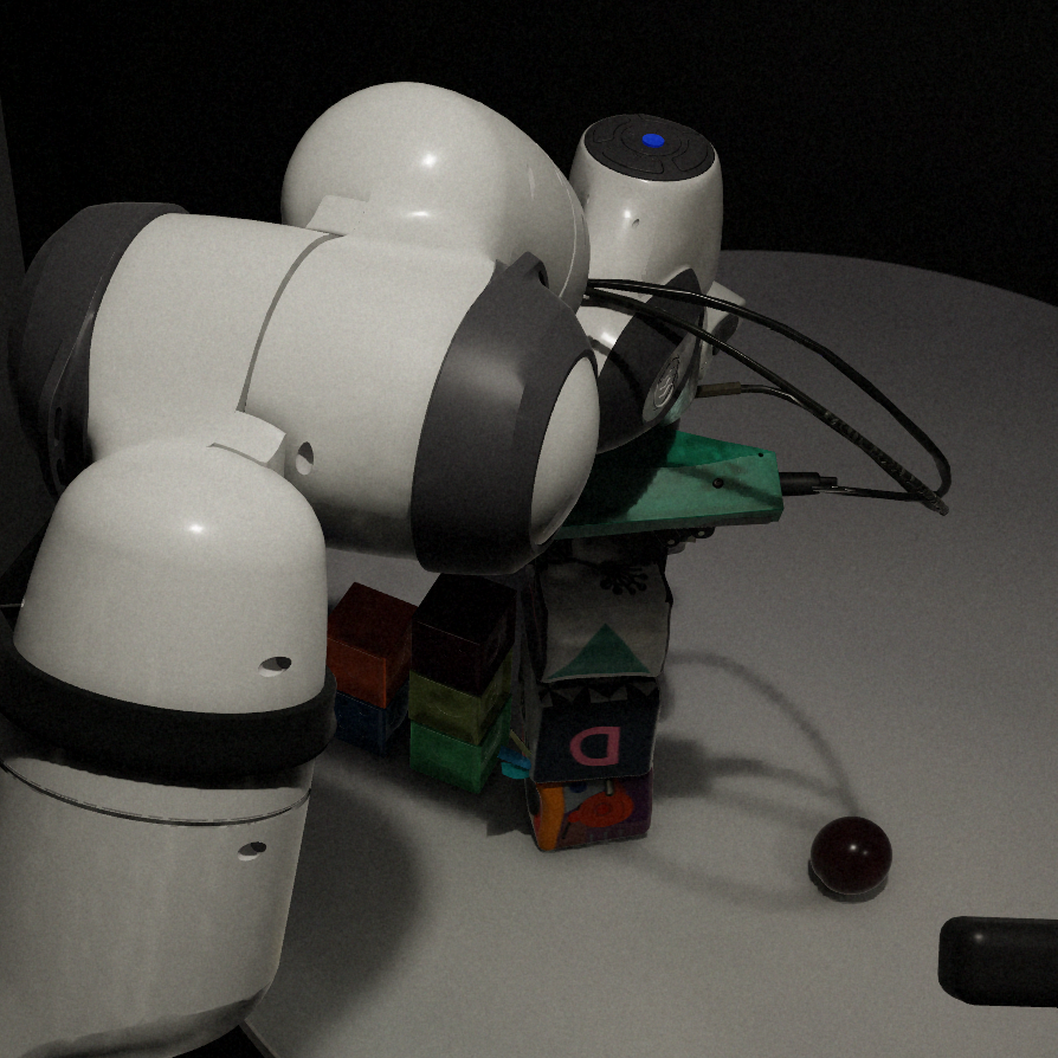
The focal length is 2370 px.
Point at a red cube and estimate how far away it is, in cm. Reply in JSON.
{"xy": [459, 651], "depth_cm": 157.4}
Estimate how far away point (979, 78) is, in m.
2.090
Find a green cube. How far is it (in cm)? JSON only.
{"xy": [430, 756], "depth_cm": 166.5}
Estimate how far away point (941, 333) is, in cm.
202.8
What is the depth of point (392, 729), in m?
1.689
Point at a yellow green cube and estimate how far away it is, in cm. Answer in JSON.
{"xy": [450, 709], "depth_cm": 161.5}
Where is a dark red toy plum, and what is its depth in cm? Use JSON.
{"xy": [858, 851], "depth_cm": 157.7}
